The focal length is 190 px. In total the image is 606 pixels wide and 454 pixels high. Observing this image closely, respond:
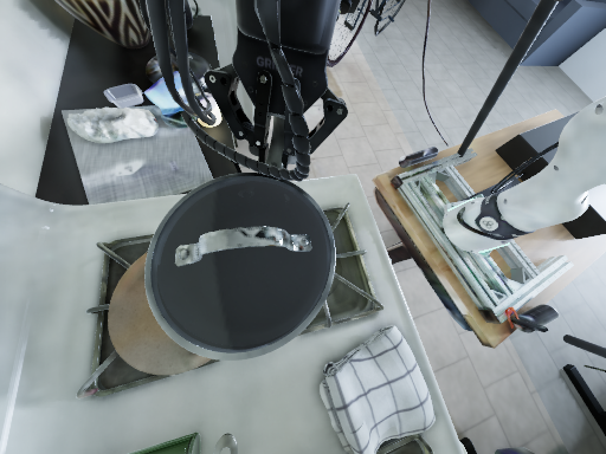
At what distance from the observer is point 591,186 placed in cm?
32.5

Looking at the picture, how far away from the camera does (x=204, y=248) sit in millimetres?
138

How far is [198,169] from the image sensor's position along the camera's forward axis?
56.9 centimetres

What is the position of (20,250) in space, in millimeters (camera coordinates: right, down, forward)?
(-394, 32, 264)

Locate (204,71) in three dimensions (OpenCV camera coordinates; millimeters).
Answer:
(-364, -573, 695)

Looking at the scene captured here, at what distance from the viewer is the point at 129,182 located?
52.4 centimetres

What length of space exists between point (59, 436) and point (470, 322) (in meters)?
0.865

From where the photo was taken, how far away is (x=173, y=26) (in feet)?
0.235

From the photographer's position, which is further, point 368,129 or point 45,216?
point 368,129

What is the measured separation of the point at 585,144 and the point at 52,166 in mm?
1158

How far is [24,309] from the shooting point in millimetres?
254

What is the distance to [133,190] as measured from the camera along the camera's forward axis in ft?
1.697

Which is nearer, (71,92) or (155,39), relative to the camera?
(155,39)

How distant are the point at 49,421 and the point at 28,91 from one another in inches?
31.91

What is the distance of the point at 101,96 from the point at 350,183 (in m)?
0.861

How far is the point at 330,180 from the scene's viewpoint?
416 millimetres

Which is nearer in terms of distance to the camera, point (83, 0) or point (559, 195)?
point (559, 195)
